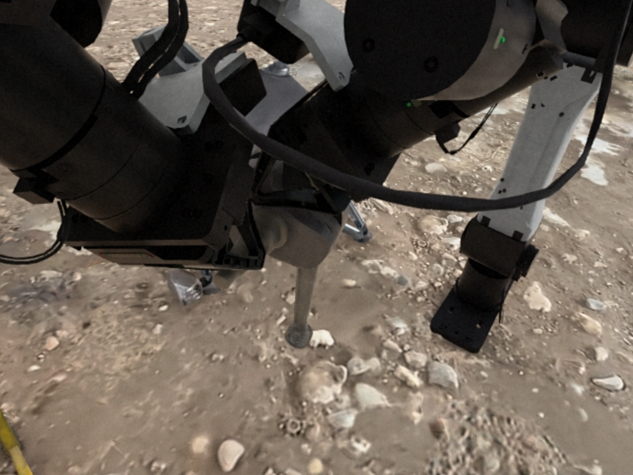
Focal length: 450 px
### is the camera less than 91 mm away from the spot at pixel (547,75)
no

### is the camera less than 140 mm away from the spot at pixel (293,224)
no

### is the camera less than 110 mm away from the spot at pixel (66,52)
no

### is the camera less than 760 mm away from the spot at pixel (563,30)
yes

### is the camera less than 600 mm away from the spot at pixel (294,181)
yes

